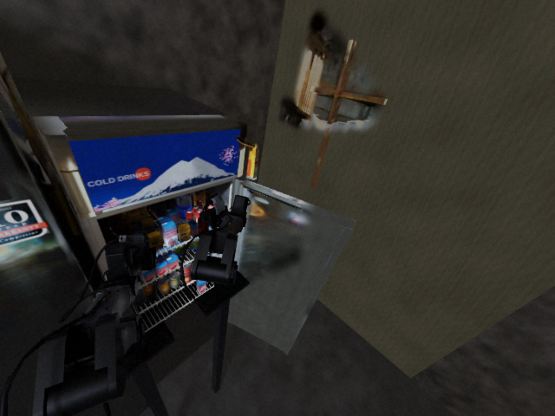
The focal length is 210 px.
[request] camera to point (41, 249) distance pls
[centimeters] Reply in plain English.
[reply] Estimated at 49.8 cm.
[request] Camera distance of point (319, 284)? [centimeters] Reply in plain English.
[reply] Somewhere near 108.5 cm.
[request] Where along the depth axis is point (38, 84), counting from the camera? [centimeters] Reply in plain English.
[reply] Around 72.2 cm.
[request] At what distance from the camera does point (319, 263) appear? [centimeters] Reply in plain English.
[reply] 102.7 cm.
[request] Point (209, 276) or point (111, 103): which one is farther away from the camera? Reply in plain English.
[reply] The farther one is point (111, 103).
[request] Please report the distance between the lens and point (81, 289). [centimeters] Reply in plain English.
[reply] That's 61.9 cm.
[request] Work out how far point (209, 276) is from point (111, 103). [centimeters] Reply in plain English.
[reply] 68.9 cm or so.
